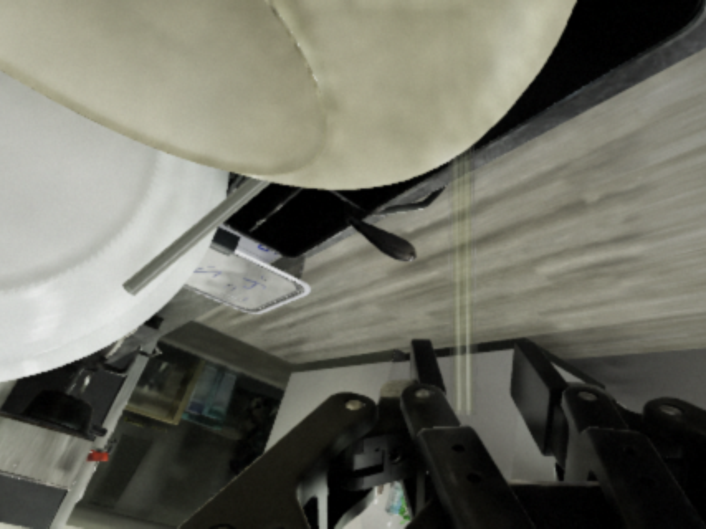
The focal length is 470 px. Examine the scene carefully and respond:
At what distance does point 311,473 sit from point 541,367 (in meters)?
0.082

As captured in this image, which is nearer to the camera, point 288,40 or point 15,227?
point 288,40

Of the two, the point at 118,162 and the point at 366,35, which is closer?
the point at 366,35

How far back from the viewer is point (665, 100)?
1.246 meters

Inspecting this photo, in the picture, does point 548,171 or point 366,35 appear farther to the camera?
point 548,171

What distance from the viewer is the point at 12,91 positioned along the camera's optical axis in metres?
0.204

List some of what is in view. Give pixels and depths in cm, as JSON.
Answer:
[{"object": "dark utensil", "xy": [392, 247], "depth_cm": 22.4}, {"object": "clear straw", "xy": [462, 214], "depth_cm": 18.1}, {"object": "thin grey straw", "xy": [149, 270], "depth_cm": 22.7}]

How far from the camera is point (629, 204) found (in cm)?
163.1

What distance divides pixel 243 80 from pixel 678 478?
0.463 ft

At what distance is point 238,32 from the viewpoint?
3.56 inches

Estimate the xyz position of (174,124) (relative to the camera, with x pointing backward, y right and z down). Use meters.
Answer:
(-0.151, -0.057, -0.044)

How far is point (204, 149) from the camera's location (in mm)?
163

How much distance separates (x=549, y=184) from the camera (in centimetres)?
166.0

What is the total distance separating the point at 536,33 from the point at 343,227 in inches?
7.52

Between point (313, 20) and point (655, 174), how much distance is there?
1.734 m

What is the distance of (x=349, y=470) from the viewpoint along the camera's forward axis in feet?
0.391

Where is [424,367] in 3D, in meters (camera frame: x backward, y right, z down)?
(-0.143, 0.022, 0.032)

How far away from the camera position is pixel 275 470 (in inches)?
3.70
